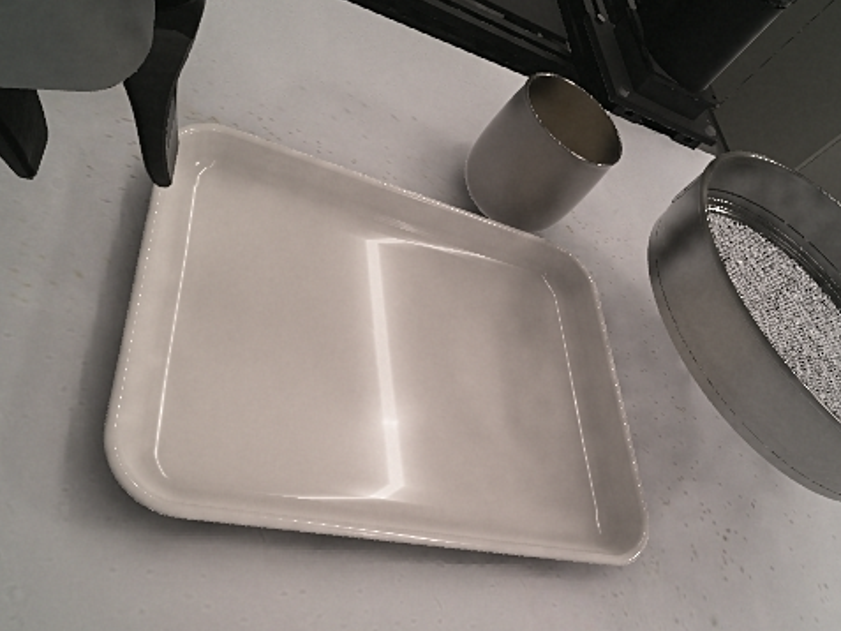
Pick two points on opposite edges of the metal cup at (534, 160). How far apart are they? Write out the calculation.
Real span: about 9.6 cm
Endpoints: (485, 214), (593, 98)
Span in pixels = sqrt((593 - 485)^2 + (214 - 98)^2) = 158 px
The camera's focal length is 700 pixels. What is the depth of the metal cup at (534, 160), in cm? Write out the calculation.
Depth = focal length * real span / span in pixels = 700 * 9.6 / 158 = 42.5 cm
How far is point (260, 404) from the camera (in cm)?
29.2
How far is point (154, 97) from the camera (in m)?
0.188
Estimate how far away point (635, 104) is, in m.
0.583
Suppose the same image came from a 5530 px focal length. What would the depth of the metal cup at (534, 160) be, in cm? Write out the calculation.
Depth = focal length * real span / span in pixels = 5530 * 9.6 / 158 = 336.0 cm
